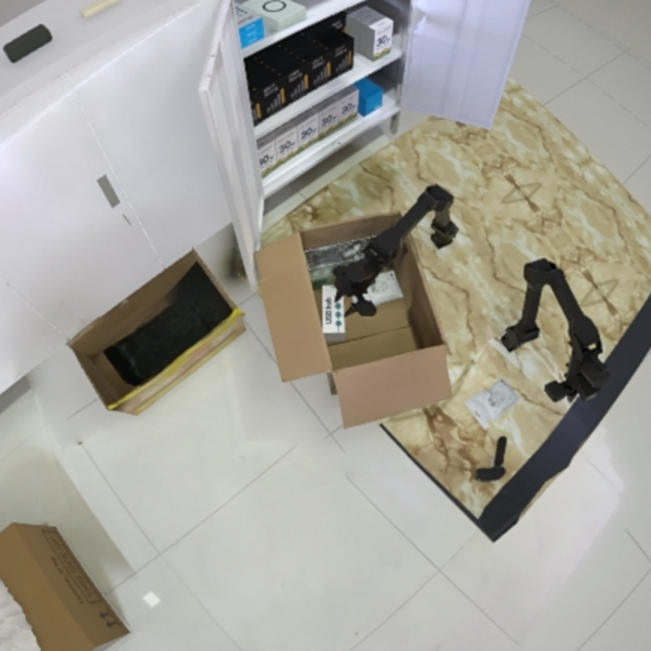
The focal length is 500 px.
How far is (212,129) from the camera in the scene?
2.955 feet

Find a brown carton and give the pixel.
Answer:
[29, 593]

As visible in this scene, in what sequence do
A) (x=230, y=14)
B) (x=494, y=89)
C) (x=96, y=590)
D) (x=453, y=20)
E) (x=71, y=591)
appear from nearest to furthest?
(x=230, y=14) → (x=71, y=591) → (x=96, y=590) → (x=453, y=20) → (x=494, y=89)

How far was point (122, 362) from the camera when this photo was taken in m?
1.53

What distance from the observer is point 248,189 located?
1.34m

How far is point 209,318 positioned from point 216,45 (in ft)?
3.01

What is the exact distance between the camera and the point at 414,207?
54.19 inches

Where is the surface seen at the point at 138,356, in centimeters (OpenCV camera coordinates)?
(-60.1, 10.7, 153.9)

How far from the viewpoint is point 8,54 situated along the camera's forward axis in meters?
0.78

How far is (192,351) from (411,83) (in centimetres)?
129.0

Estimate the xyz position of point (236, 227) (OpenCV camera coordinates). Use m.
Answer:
(-0.223, -0.245, 1.218)

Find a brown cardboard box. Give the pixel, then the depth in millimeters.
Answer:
(378, 351), 1631 millimeters

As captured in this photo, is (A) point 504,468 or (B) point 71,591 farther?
(A) point 504,468

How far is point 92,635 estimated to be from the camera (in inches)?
42.74

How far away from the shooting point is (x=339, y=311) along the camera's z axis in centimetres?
161.0

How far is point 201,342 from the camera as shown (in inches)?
58.68

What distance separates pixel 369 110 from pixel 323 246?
24.79 inches

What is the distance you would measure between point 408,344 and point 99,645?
4.330ft

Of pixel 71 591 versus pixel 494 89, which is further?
pixel 494 89
